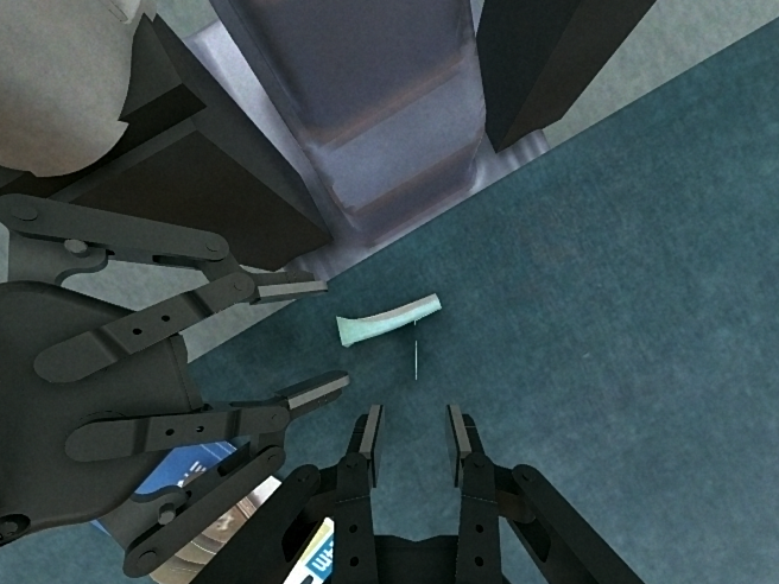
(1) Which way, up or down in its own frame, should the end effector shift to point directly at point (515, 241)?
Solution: up
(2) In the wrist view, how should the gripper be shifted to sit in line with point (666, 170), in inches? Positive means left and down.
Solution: (-7.3, -5.7)
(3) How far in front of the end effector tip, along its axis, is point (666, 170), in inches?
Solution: 4.0
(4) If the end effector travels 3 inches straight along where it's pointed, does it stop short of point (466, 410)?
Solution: no
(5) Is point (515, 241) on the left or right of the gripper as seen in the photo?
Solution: right
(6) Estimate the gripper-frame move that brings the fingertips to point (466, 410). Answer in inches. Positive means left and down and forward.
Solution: (-1.6, 1.2, 2.1)
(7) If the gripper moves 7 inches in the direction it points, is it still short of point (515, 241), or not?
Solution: no
